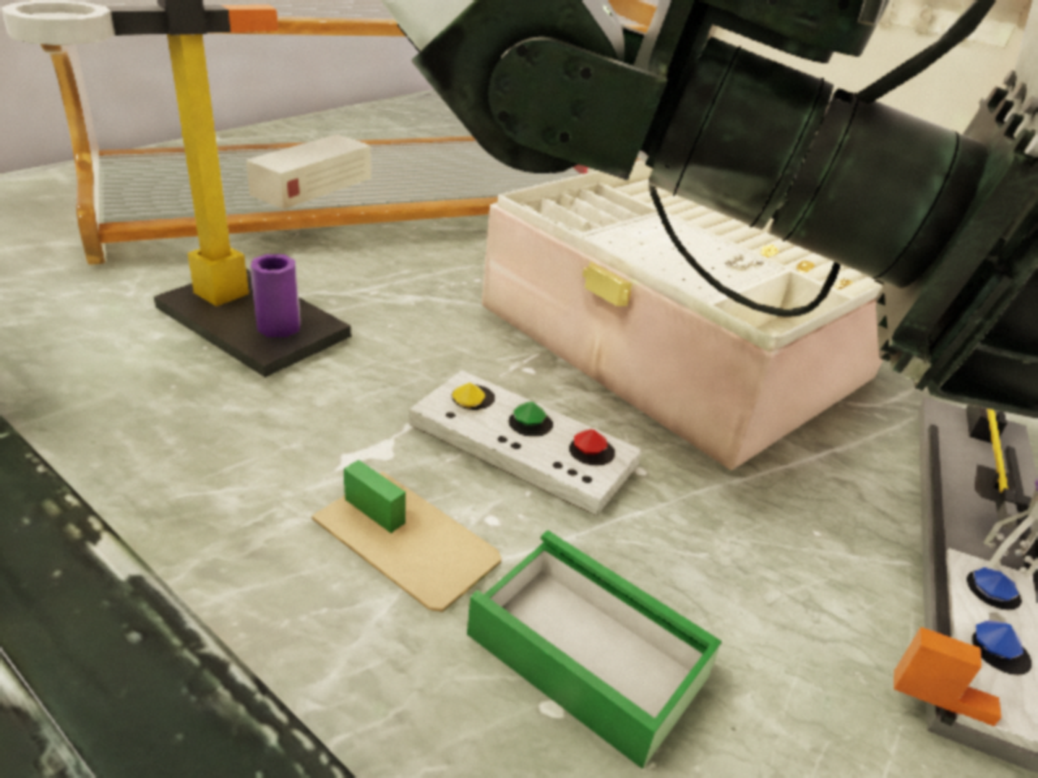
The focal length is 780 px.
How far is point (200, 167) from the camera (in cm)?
47.7
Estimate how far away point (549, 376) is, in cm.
50.9
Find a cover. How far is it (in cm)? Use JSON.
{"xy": [372, 503], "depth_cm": 37.8}
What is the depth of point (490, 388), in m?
0.470
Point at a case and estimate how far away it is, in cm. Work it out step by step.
Location: (613, 663)
Edges: (504, 575), (686, 708)
Size in pixels = sqrt((686 - 504)**2 + (708 - 575)**2) = 225 px
Actual size ~ 9.2 cm
Depth = focal length * actual size / size in pixels = 780 * 9.2 / 225 = 31.9 cm
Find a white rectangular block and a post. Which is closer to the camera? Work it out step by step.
White rectangular block: pixel (492, 441), depth ~ 42.9 cm
Post: pixel (203, 201), depth ~ 49.0 cm
Depths: 42.9 < 49.0
Closer to the camera: white rectangular block
